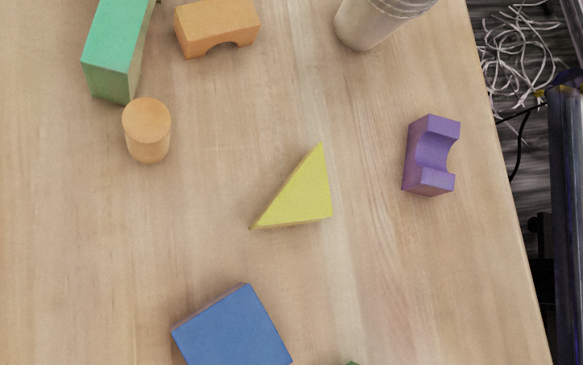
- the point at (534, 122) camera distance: 1.857 metres.
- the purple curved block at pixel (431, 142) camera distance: 0.473 metres.
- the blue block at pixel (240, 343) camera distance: 0.366 metres.
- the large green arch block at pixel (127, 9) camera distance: 0.349 metres.
